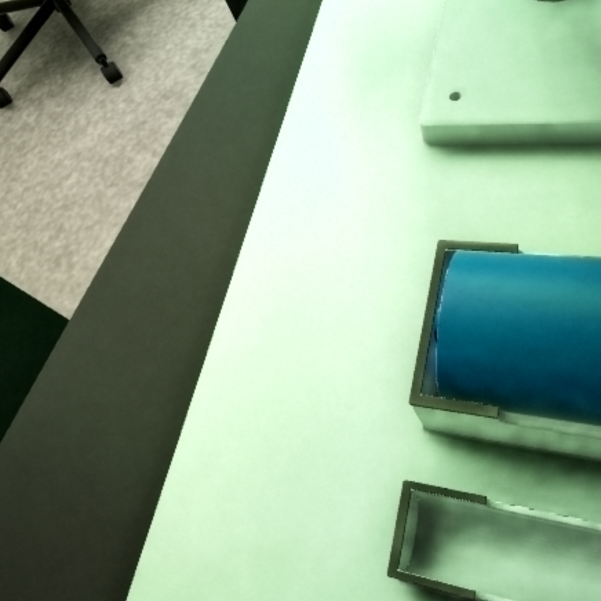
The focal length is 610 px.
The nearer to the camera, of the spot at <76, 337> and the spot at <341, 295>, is the spot at <341, 295>.
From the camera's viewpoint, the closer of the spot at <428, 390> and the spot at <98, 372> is the spot at <428, 390>.
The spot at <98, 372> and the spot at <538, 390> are 13 cm apart.
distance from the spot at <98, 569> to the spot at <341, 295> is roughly 9 cm
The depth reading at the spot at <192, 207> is 20 cm.
